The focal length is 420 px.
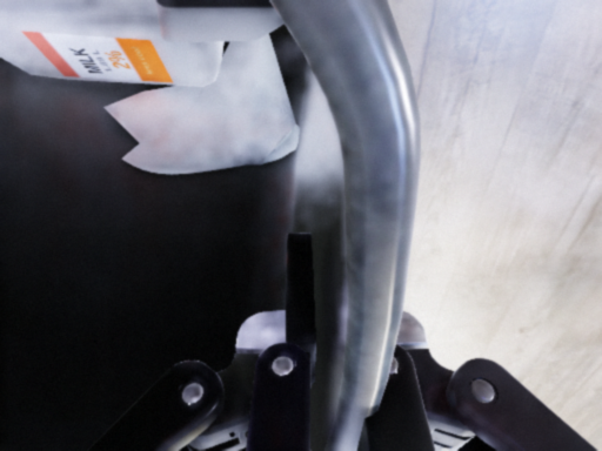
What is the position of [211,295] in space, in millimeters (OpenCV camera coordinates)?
(-55, 43, 261)

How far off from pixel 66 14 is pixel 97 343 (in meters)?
0.25

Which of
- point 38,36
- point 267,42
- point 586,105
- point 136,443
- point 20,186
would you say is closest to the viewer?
point 136,443

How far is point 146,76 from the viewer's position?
38.2cm

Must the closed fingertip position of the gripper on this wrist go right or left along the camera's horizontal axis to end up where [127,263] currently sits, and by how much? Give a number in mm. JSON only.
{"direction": "left", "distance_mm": 118}

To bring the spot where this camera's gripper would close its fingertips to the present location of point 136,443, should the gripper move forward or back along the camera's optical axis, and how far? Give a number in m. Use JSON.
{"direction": "back", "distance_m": 0.053}

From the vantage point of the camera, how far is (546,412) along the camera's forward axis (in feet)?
0.27

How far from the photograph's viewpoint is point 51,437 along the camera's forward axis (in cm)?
20.0

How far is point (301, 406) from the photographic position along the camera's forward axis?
0.271 feet

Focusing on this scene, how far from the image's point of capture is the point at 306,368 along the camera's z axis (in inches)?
3.50

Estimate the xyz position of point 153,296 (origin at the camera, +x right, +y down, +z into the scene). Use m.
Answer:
(-0.089, 0.043, 0.256)

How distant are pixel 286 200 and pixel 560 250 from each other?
2.493 ft

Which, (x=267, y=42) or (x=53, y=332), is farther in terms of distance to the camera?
(x=267, y=42)

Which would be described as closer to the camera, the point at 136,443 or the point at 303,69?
the point at 136,443

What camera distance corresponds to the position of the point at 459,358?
3.749 ft

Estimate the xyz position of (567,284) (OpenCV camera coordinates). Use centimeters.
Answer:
(57.2, 12.7, 91.1)

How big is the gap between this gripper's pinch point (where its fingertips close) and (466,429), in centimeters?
6.2

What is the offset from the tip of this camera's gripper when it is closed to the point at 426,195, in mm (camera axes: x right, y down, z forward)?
(223, -64, 650)

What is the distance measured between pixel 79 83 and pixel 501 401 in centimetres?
45.0

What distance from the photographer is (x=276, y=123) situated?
342 millimetres

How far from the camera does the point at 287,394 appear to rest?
8.5cm

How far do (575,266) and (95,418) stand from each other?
36.95 inches

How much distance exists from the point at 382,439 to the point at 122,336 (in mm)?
198

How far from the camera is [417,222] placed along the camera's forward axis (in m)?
0.83

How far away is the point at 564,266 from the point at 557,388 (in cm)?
53.5

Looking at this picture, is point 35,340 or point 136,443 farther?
point 35,340

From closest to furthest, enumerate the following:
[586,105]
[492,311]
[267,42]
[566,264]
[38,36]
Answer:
[38,36] → [267,42] → [586,105] → [566,264] → [492,311]
